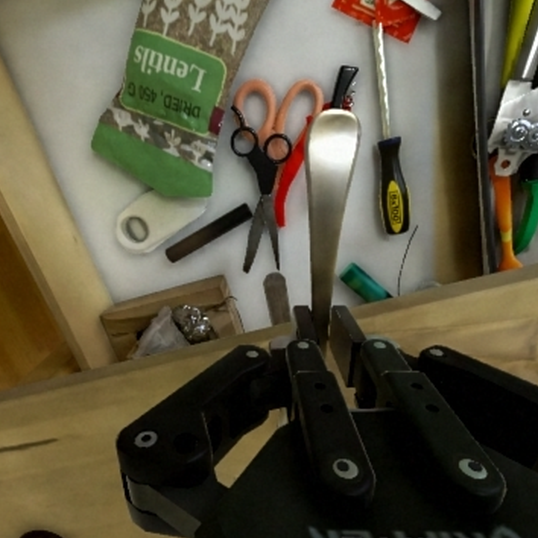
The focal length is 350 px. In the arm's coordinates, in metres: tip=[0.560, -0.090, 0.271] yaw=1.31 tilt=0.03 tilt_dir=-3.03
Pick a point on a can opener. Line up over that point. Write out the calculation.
Can opener: pixel (525, 125)
Where the gripper would land: (283, 234)
Gap right in the image: about 0.215 m
Gap up in the image: about 0.103 m
Image right, in the arm's axes = (cos(yaw), sin(yaw)) = (cos(1.31), sin(1.31)) = (0.258, 0.966)
Image up, in the arm's axes = (-sin(yaw), cos(yaw)) = (-0.966, 0.258)
Move = gap right * image right + gap up * image up = 0.215 * (0.258, 0.966) + 0.103 * (-0.966, 0.258) = (-0.044, 0.234) m
Target = tip + move = (0.560, -0.090) + (-0.044, 0.234) = (0.516, 0.144) m
Length of the move = sqrt((-0.044)^2 + 0.234^2) = 0.238 m
Lined up before moving (within 0.02 m)? 0.238 >= 0.02, so no
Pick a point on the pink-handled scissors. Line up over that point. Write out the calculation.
Pink-handled scissors: pixel (291, 166)
Where the gripper would land: (283, 234)
Gap right in the image: about 0.005 m
Gap up in the image: about 0.071 m
Image right, in the arm's axes = (cos(yaw), sin(yaw)) = (cos(1.31), sin(1.31)) = (0.258, 0.966)
Image up, in the arm's axes = (-sin(yaw), cos(yaw)) = (-0.966, 0.258)
Move = gap right * image right + gap up * image up = 0.005 * (0.258, 0.966) + 0.071 * (-0.966, 0.258) = (-0.067, 0.023) m
Target = tip + move = (0.560, -0.090) + (-0.067, 0.023) = (0.493, -0.067) m
Length of the move = sqrt((-0.067)^2 + 0.023^2) = 0.071 m
Lined up before moving (within 0.02 m)? 0.071 >= 0.02, so no
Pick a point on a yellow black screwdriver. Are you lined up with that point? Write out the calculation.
Yellow black screwdriver: pixel (391, 180)
Where the gripper would land: (283, 234)
Gap right in the image: about 0.104 m
Gap up in the image: about 0.058 m
Image right, in the arm's axes = (cos(yaw), sin(yaw)) = (cos(1.31), sin(1.31)) = (0.258, 0.966)
Image up, in the arm's axes = (-sin(yaw), cos(yaw)) = (-0.966, 0.258)
Move = gap right * image right + gap up * image up = 0.104 * (0.258, 0.966) + 0.058 * (-0.966, 0.258) = (-0.029, 0.115) m
Target = tip + move = (0.560, -0.090) + (-0.029, 0.115) = (0.531, 0.025) m
Length of the move = sqrt((-0.029)^2 + 0.115^2) = 0.119 m
Lined up (within 0.02 m)? 0.119 >= 0.02, so no
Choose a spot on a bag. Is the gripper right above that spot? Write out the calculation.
Bag: pixel (193, 3)
Where the gripper would land: (283, 234)
Gap right in the image: about -0.080 m
Gap up in the image: about 0.192 m
Image right, in the arm's axes = (cos(yaw), sin(yaw)) = (cos(1.31), sin(1.31)) = (0.258, 0.966)
Image up, in the arm's axes = (-sin(yaw), cos(yaw)) = (-0.966, 0.258)
Move = gap right * image right + gap up * image up = -0.080 * (0.258, 0.966) + 0.192 * (-0.966, 0.258) = (-0.206, -0.028) m
Target = tip + move = (0.560, -0.090) + (-0.206, -0.028) = (0.354, -0.118) m
Length of the move = sqrt((-0.206)^2 + (-0.028)^2) = 0.208 m
Lined up (within 0.02 m)? 0.208 >= 0.02, so no
